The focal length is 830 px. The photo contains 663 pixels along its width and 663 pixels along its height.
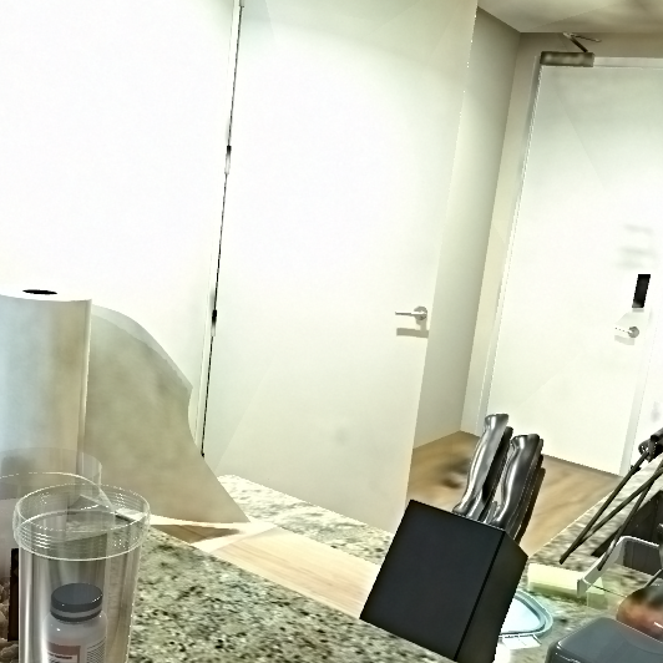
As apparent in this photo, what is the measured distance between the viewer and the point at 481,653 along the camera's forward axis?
939 millimetres

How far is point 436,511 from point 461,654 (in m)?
0.16

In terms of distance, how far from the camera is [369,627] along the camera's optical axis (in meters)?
0.89

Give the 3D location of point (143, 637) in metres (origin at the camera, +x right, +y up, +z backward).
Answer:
(-0.185, -0.304, -0.822)

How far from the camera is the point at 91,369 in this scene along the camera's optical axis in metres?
1.22

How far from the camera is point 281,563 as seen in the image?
47.56 inches

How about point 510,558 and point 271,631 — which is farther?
point 510,558

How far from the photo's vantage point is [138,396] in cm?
124.3

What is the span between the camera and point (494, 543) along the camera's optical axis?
36.32 inches

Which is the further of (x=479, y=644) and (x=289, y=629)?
(x=479, y=644)

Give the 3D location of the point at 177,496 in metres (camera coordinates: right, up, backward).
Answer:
(-0.239, -0.259, -1.300)

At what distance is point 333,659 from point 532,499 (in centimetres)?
34.8

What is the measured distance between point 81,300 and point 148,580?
36.3cm

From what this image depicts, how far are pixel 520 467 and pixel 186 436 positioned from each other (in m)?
0.54

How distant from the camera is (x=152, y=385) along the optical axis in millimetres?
1241

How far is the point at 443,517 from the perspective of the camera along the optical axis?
964 mm

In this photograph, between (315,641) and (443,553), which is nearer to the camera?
(315,641)
